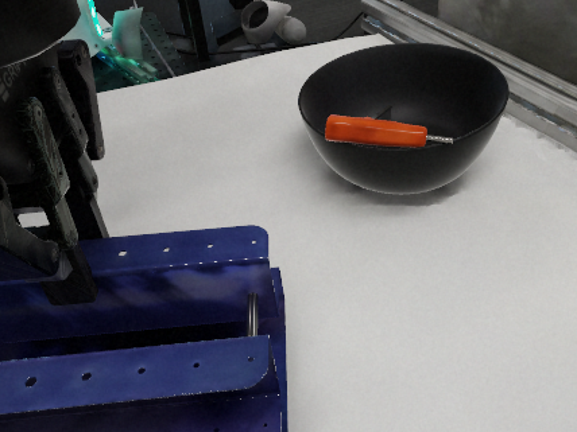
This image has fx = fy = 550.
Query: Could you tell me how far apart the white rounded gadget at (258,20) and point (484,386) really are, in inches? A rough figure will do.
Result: Approx. 28 inches
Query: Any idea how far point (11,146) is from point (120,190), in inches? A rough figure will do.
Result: Approx. 11 inches
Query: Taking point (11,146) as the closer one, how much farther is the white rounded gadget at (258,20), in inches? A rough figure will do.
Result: Approx. 26 inches
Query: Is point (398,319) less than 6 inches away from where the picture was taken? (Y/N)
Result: N
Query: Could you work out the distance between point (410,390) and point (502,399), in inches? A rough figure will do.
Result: Approx. 2 inches
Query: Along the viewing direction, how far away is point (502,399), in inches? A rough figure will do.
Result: Approx. 12 inches
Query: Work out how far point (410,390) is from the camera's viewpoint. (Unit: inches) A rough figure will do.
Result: Approx. 13 inches
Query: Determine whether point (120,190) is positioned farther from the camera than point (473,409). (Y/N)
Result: Y
